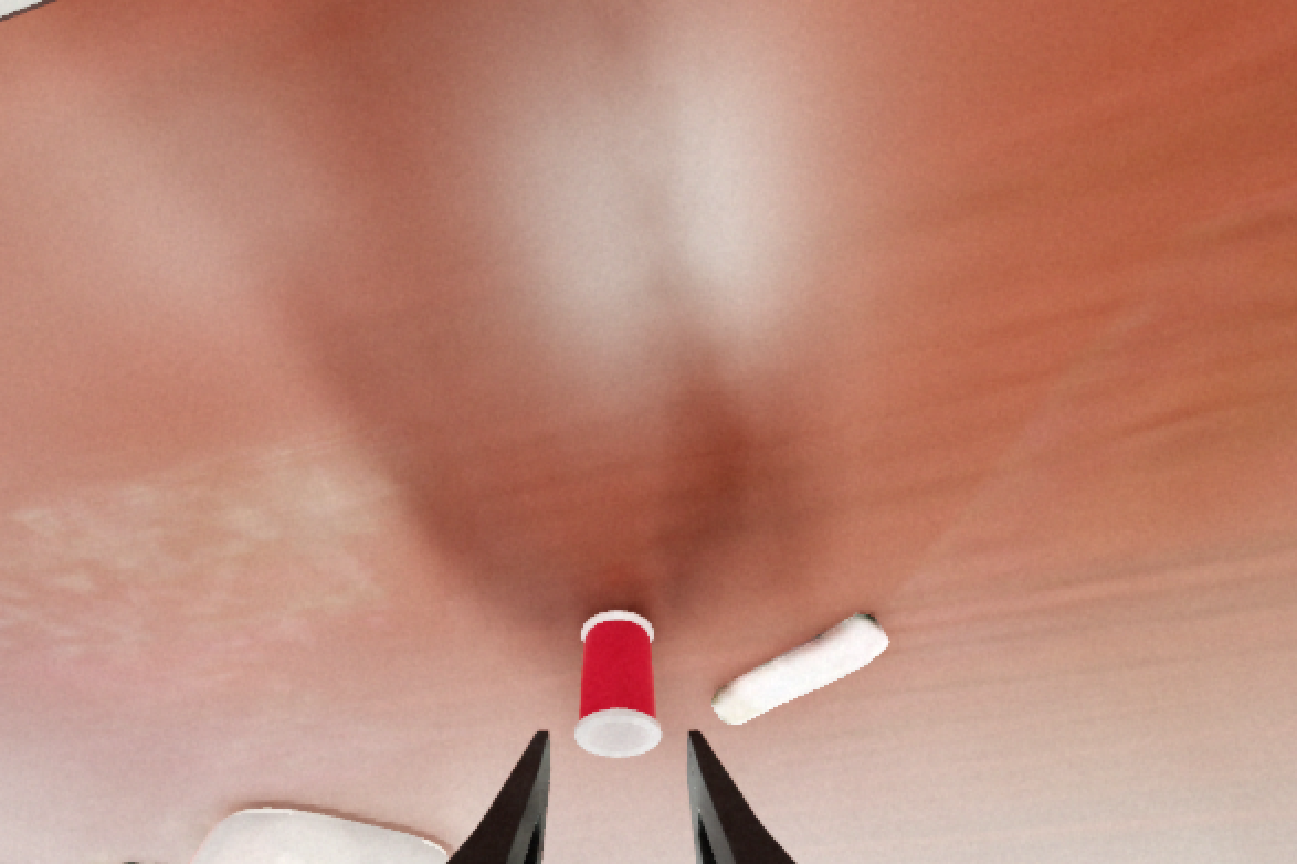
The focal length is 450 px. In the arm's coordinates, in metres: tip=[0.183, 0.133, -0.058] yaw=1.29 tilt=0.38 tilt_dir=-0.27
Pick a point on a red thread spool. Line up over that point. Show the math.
Red thread spool: at (610, 725)
Going straight down, the gripper lands at: (617, 627)
Gap right in the picture ~ -0.002 m
Gap up in the picture ~ -0.009 m
Picture right, in the arm's axes = (cos(yaw), sin(yaw)) = (cos(1.29), sin(1.29)) = (0.277, 0.961)
Picture up, in the arm's axes = (-sin(yaw), cos(yaw)) = (-0.961, 0.277)
Move = gap right * picture right + gap up * picture up = -0.002 * (0.277, 0.961) + (-0.009) * (-0.961, 0.277) = (0.008, -0.004) m
Target = tip + move = (0.183, 0.133) + (0.008, -0.004) = (0.191, 0.129) m
Distance to move = sqrt(0.008**2 + (-0.004)**2) = 0.009 m
Lined up already (within 0.02 m)? 0.009 < 0.02, so yes
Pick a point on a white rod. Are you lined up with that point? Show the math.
White rod: at (800, 675)
Going straight down, the gripper lands at: (617, 627)
Gap right in the picture ~ 0.059 m
Gap up in the picture ~ -0.015 m
Picture right, in the arm's axes = (cos(yaw), sin(yaw)) = (cos(1.29), sin(1.29)) = (0.277, 0.961)
Picture up, in the arm's axes = (-sin(yaw), cos(yaw)) = (-0.961, 0.277)
Move = gap right * picture right + gap up * picture up = 0.059 * (0.277, 0.961) + (-0.015) * (-0.961, 0.277) = (0.031, 0.053) m
Target = tip + move = (0.183, 0.133) + (0.031, 0.053) = (0.214, 0.186) m
Distance to move = sqrt(0.031**2 + 0.053**2) = 0.061 m
Lined up (within 0.02 m)? 0.061 >= 0.02, so no
